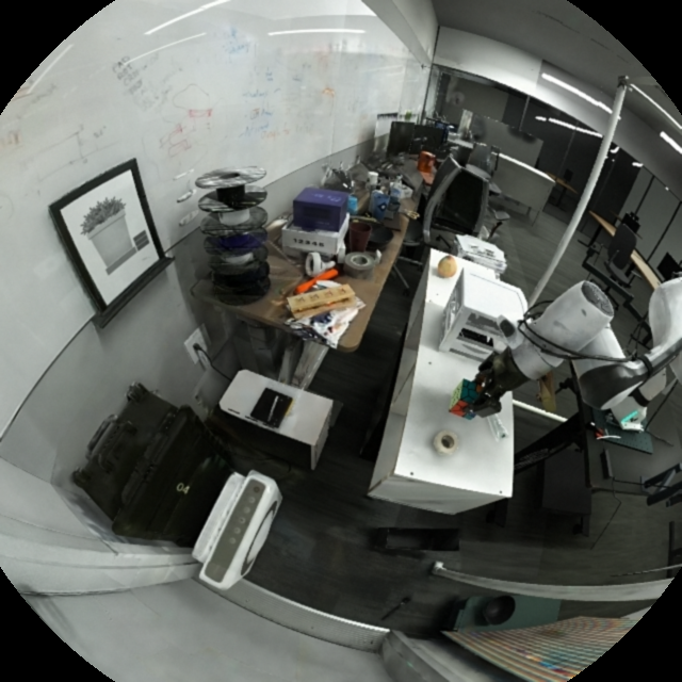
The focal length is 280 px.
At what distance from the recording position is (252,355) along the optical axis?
1.324m

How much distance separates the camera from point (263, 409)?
39.82 inches

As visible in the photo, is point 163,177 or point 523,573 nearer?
point 163,177

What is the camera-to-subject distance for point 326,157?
61.68 inches

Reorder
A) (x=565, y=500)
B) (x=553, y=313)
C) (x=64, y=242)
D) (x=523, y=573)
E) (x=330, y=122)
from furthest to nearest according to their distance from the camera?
(x=330, y=122) > (x=565, y=500) > (x=523, y=573) > (x=64, y=242) > (x=553, y=313)

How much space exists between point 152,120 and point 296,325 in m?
0.749

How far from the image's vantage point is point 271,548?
989 mm

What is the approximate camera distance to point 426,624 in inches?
30.25

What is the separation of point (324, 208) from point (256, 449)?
1.131 meters

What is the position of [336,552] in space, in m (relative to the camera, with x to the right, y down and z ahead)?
(-0.021, 0.939, 1.008)

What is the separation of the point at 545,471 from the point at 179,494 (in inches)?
67.42

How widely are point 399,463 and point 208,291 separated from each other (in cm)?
82.5

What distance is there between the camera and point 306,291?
3.128 ft

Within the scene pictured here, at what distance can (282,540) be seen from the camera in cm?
101.9

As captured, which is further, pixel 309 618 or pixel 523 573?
pixel 523 573

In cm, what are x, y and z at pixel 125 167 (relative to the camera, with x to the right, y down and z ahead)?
(-54.1, -43.4, 46.4)

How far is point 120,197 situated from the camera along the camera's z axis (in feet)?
1.624
